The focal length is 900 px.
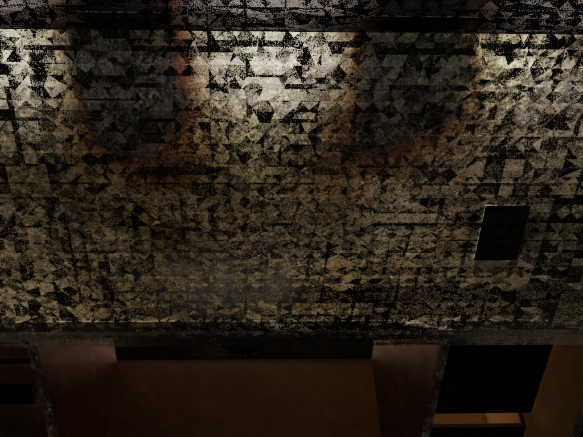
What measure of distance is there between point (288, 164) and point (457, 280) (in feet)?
1.201

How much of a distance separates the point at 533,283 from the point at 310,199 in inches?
15.94

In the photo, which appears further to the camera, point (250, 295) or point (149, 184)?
point (250, 295)

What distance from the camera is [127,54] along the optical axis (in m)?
1.200

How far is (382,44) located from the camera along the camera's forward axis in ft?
3.943

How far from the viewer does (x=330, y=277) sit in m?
1.485

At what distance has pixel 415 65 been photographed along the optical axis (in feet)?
3.936

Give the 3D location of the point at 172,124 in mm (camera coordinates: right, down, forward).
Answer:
(-168, -133, 1275)

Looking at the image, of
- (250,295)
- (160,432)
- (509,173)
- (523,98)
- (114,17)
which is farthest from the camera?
(160,432)

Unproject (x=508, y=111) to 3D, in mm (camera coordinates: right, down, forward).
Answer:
(302, -148, 1253)

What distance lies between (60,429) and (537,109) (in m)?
1.071

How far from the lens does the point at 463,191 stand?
134.4 centimetres

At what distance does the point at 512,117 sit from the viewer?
1286mm

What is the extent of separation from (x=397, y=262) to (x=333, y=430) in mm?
947

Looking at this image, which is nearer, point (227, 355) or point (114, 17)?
point (114, 17)

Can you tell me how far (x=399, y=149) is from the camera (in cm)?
131.7

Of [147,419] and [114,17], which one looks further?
[147,419]

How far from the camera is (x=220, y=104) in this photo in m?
1.256

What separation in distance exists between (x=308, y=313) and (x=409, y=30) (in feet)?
1.776

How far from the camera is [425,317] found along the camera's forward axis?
4.994 ft

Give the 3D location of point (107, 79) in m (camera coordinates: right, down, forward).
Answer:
(-0.244, -0.184, 1.199)

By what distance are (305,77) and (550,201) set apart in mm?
428

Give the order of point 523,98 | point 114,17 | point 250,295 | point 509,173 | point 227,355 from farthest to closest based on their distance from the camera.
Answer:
point 227,355 > point 250,295 > point 509,173 > point 523,98 > point 114,17
